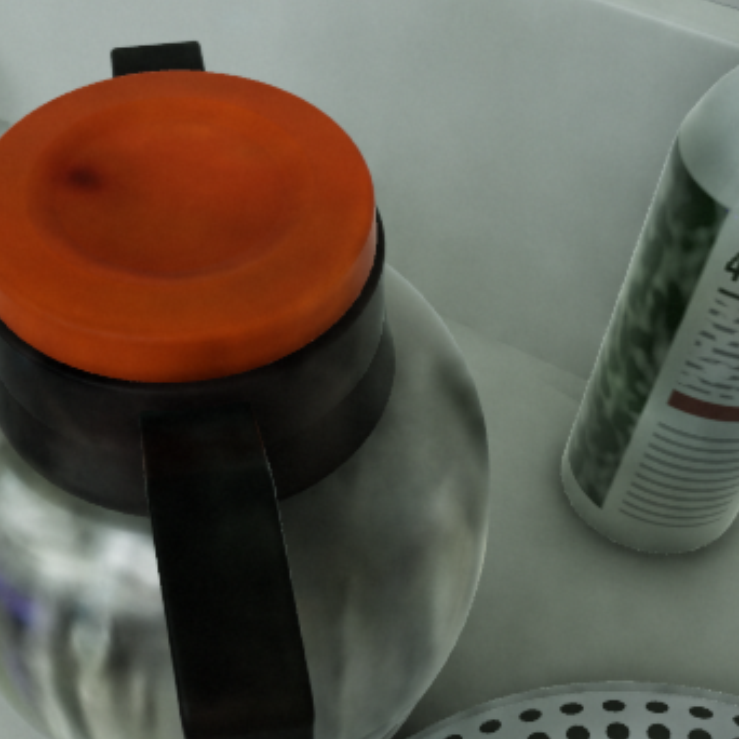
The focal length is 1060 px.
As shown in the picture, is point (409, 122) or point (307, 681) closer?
point (307, 681)

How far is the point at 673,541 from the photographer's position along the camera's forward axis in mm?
386

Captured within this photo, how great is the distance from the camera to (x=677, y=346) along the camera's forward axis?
1.066 feet

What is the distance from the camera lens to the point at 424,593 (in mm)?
258

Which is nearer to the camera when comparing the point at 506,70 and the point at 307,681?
the point at 307,681

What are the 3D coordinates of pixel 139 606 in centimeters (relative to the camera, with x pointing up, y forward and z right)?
(-5.3, 22.9, -5.2)

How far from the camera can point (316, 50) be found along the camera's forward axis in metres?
0.417

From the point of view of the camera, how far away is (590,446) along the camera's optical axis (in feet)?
1.249

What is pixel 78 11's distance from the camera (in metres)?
0.469

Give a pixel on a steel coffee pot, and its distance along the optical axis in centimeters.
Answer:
[143, 560], 23.0 centimeters

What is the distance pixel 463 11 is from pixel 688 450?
162 millimetres

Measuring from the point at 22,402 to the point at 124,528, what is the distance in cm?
3.5

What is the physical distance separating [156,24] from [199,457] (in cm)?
30.4

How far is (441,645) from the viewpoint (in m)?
0.282

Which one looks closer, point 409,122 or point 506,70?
point 506,70

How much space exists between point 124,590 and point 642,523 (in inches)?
8.46

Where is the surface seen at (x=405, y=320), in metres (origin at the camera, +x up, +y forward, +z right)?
(0.012, 0.283, 0.009)

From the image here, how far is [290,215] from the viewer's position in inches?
8.96
